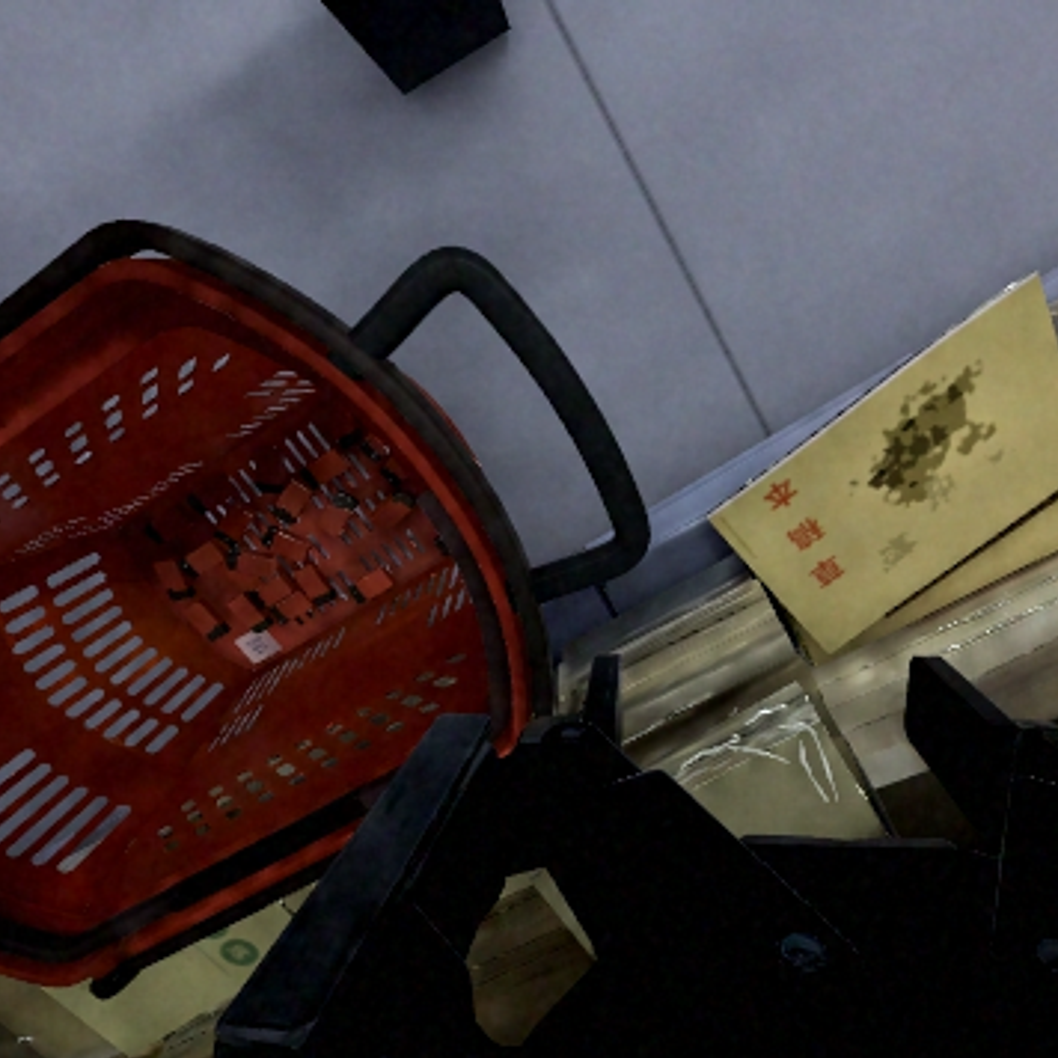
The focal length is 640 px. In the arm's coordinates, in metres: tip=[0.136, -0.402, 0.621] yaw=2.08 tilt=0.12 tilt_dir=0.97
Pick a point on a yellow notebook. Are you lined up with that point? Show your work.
Yellow notebook: at (946, 471)
Going straight down, the gripper lands at: (646, 413)
Error right in the image: about 0.213 m
Error up in the image: about -0.022 m
Image right, in the arm's axes = (cos(yaw), sin(yaw)) = (cos(2.08), sin(2.08)) = (-0.487, 0.873)
Image up, in the arm's axes = (-sin(yaw), cos(yaw)) = (-0.873, -0.487)
Move = error right * image right + error up * image up = 0.213 * (-0.487, 0.873) + (-0.022) * (-0.873, -0.487) = (-0.085, 0.197) m
Goal = tip + move = (0.136, -0.402) + (-0.085, 0.197) = (0.051, -0.205) m
Length of the move = sqrt((-0.085)^2 + 0.197^2) = 0.215 m
Lined up (within 0.02 m)? 0.215 >= 0.02, so no
